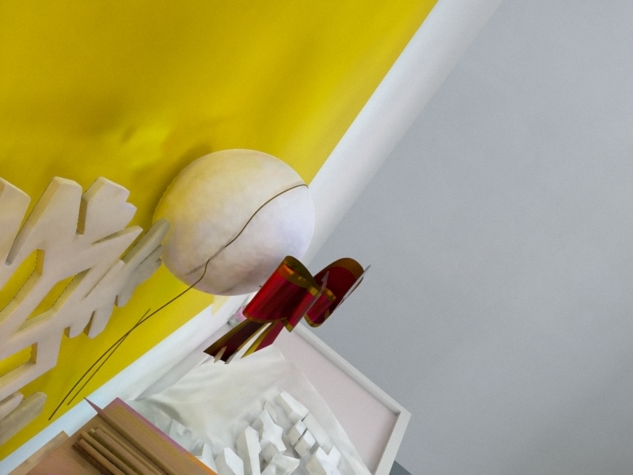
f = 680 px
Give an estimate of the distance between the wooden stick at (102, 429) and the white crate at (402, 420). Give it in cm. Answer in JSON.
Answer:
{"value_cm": 99.2}
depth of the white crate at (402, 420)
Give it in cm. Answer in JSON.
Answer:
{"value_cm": 133.7}
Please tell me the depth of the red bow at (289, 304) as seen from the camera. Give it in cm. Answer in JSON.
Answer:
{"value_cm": 42.6}
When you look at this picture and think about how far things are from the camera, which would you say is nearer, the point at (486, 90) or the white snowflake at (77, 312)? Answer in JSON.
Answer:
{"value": "white snowflake at (77, 312)"}
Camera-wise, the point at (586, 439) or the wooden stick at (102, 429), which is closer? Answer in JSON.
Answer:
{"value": "wooden stick at (102, 429)"}
